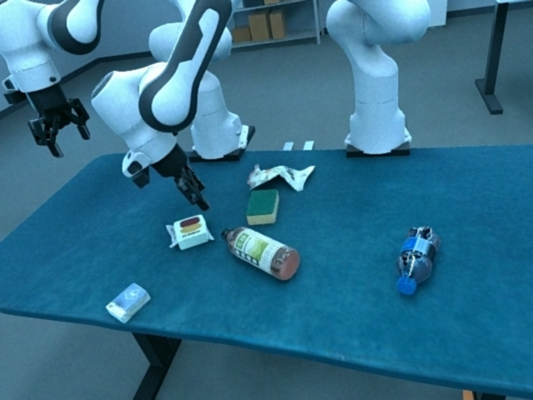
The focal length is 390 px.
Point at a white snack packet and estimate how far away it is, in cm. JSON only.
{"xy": [185, 234], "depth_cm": 90.5}
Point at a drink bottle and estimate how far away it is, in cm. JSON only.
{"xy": [244, 242], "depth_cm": 80.0}
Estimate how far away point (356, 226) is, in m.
0.870
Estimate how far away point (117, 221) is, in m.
1.058
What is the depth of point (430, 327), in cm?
63.6
